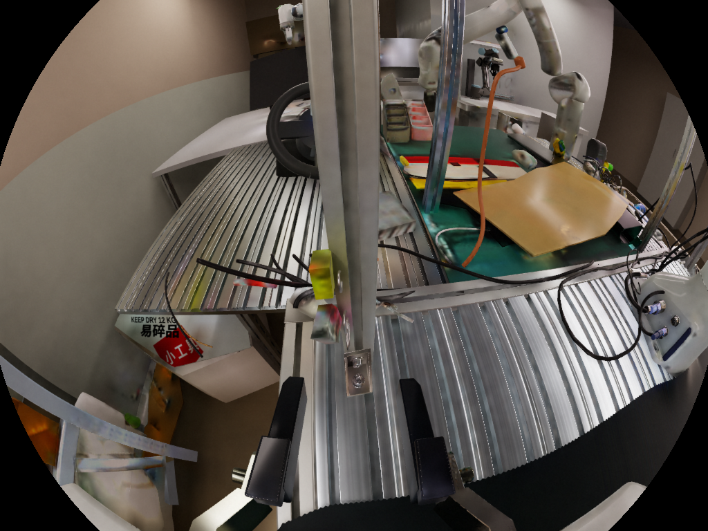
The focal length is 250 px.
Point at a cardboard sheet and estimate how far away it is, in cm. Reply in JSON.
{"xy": [580, 207], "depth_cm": 45.4}
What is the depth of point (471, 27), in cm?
59.6
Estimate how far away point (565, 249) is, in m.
0.416
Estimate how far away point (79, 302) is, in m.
0.595
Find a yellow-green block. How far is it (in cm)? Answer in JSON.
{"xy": [323, 290], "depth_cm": 15.4}
